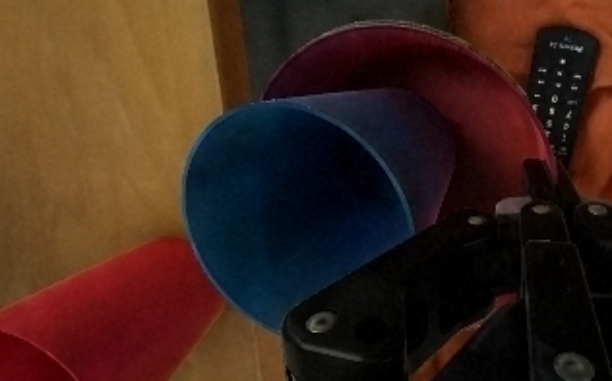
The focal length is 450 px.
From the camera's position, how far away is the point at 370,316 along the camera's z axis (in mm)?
88

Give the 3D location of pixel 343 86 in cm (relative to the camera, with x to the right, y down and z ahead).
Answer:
(1.9, -4.7, 20.0)

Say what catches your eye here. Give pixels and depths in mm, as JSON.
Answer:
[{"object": "red plastic cup", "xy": [126, 341], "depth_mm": 229}]

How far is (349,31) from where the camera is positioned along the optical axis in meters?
0.147

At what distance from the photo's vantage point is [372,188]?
0.698 ft

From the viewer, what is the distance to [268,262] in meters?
0.178

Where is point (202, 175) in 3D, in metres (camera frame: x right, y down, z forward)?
(-0.028, -0.006, 0.160)

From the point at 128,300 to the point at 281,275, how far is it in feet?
0.295

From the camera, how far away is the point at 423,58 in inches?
7.04

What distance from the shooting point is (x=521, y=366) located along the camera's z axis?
2.84 inches

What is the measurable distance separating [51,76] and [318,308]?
0.237 meters

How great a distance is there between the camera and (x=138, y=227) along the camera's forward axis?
0.971ft

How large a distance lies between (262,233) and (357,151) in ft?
0.186

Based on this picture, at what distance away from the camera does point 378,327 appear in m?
0.087

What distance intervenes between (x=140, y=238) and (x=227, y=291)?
14.5cm
